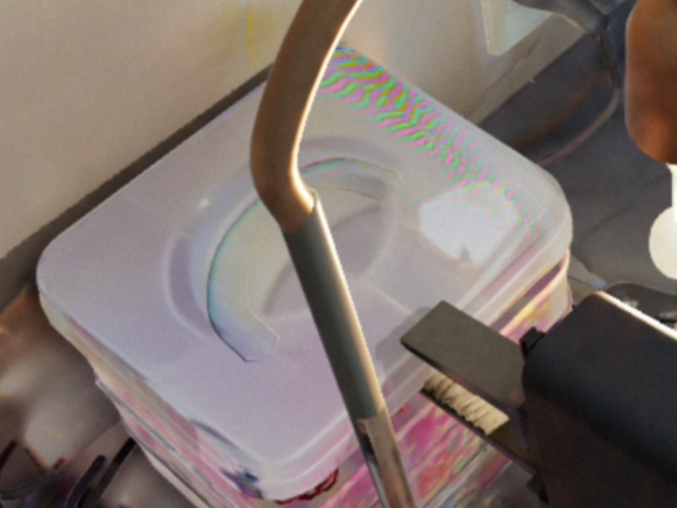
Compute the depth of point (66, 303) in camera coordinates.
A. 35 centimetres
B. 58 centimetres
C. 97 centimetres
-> B
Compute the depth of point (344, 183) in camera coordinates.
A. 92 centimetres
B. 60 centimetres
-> B
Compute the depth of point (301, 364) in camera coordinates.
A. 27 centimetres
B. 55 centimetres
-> B
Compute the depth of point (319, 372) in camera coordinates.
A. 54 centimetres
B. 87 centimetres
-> A
